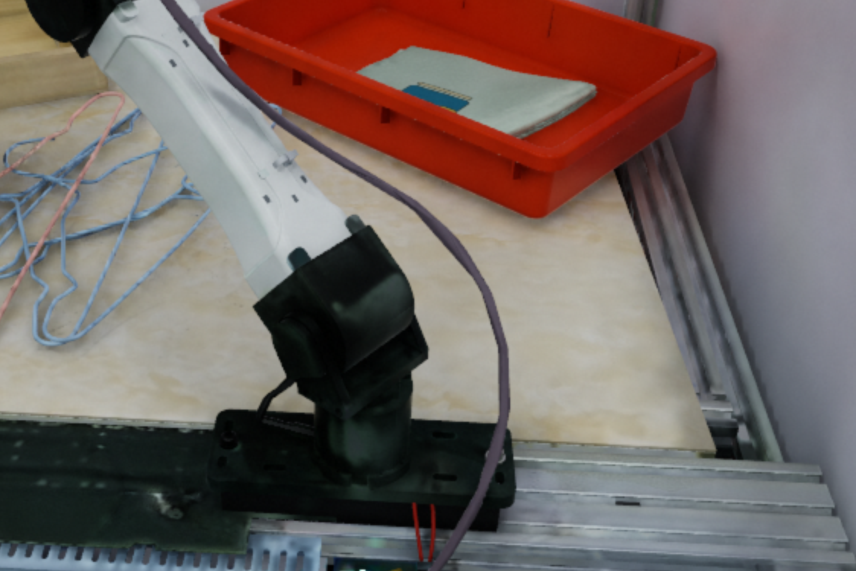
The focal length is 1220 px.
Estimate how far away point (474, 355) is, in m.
0.931
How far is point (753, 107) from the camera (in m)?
1.062
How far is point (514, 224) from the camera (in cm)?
108.0
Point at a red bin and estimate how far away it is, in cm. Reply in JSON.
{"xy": [332, 20], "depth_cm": 140.5}
